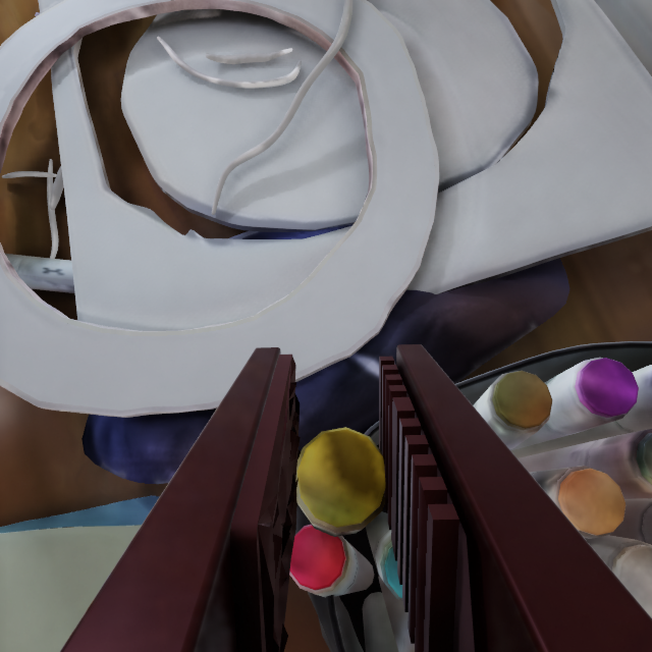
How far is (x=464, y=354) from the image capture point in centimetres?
21.0

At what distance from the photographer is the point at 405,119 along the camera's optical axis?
9.60 inches

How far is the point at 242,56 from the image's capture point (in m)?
0.28

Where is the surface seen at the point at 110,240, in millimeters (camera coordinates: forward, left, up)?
(248, 104, 41)

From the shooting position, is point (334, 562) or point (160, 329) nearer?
point (334, 562)

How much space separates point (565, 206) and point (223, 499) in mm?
226

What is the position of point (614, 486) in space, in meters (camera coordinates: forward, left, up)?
(0.110, -0.062, -0.034)

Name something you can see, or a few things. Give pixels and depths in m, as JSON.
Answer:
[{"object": "long thin strip", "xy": [339, 41], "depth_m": 0.259}, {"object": "white ring", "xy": [338, 307], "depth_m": 0.216}, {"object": "small white scrap", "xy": [263, 58], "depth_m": 0.281}, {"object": "thin white shaving", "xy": [50, 181], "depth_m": 0.289}]

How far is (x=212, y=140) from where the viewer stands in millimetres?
271

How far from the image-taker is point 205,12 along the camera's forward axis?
30.0cm

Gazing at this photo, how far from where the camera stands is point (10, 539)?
243mm

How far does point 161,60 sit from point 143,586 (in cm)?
32.1

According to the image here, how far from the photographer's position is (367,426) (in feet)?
0.68

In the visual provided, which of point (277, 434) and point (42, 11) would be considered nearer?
point (277, 434)

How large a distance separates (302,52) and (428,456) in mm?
287

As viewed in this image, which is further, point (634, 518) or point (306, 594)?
point (306, 594)

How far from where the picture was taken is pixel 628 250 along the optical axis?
0.906ft

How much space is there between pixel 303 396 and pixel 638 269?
0.20 meters
